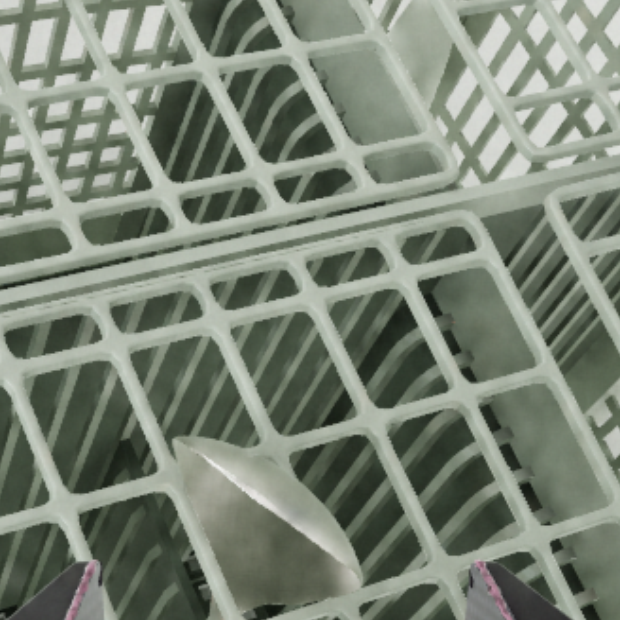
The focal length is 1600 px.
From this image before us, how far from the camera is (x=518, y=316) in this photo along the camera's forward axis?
0.735ft

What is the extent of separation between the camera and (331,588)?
19.2 cm

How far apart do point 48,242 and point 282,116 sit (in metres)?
0.079

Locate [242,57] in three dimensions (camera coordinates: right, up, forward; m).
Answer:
(-0.010, 0.036, 0.232)

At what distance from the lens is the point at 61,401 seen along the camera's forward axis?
229mm

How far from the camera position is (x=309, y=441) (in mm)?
203

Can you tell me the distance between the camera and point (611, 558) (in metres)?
0.228

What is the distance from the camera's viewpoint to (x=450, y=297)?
0.251 m

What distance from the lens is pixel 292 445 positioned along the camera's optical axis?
202mm

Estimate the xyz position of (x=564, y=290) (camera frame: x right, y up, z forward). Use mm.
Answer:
(44, 3, 279)

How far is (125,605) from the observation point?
10.32 inches

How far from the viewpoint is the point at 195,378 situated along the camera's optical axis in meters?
0.246

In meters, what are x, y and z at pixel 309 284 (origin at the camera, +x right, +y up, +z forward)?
(0.000, 0.003, 0.215)
